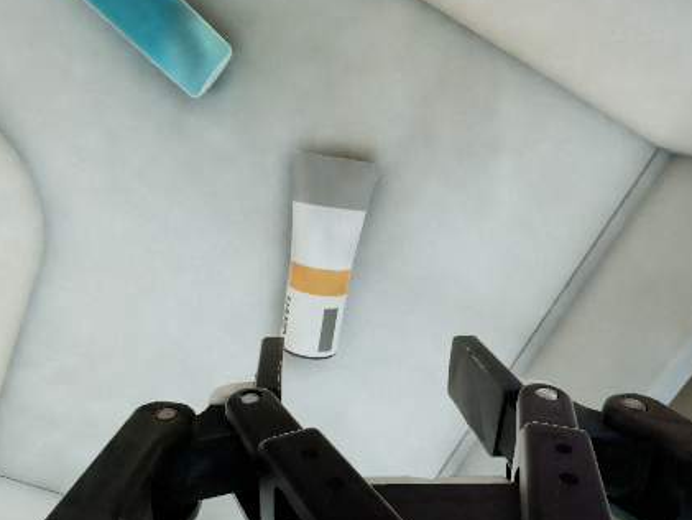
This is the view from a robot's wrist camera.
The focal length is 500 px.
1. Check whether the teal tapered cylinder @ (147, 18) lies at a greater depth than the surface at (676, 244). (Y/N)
N
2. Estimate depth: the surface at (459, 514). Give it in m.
around 0.083 m
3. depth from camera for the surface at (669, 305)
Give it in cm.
around 24.2 cm
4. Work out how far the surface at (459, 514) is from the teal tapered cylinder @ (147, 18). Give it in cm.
around 20.4 cm
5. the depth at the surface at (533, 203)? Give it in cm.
around 27.4 cm
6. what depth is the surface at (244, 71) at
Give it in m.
around 0.236 m
